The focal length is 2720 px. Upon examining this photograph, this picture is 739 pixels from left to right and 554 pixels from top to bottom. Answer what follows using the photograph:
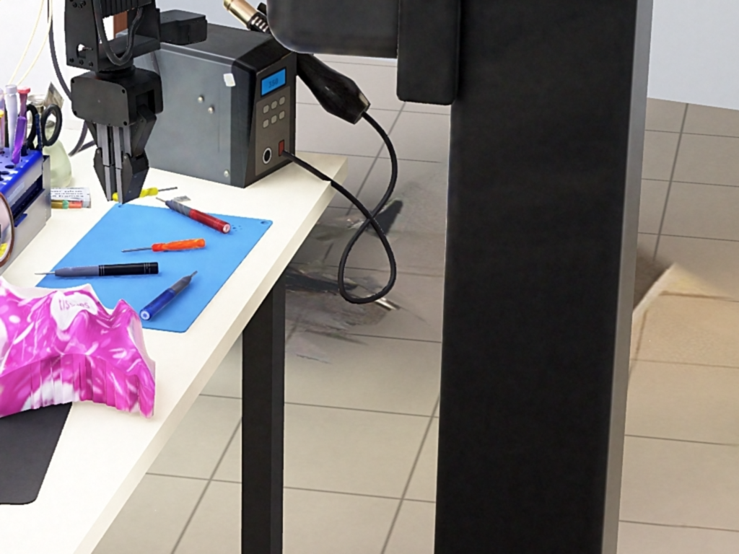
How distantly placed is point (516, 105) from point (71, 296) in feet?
1.553

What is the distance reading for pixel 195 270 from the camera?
9.678 feet

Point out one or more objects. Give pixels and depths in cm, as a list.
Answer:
- red precision screwdriver (201, 218): 307.2 cm
- pink patterned packet (69, 327): 262.9 cm
- blue precision screwdriver (151, 309): 282.1 cm
- black hot air gun (334, 86): 322.8 cm

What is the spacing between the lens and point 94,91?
2776 millimetres

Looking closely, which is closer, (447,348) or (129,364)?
(129,364)

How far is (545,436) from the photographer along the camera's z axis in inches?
110.08

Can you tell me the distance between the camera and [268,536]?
3.415 meters

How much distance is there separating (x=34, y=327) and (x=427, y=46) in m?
0.468

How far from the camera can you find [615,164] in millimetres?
2671

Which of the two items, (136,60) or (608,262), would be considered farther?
(136,60)

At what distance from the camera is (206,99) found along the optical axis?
318.3 cm

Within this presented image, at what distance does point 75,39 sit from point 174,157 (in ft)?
1.645

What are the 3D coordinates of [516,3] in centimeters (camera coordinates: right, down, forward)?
(14.2, -26.5, 263.2)

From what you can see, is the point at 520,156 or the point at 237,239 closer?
the point at 520,156

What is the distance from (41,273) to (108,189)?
15.0 cm

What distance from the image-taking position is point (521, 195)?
2705mm

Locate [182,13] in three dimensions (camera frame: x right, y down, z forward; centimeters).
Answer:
(-19.7, -27.7, 286.3)

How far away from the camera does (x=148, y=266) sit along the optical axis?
9.616 ft
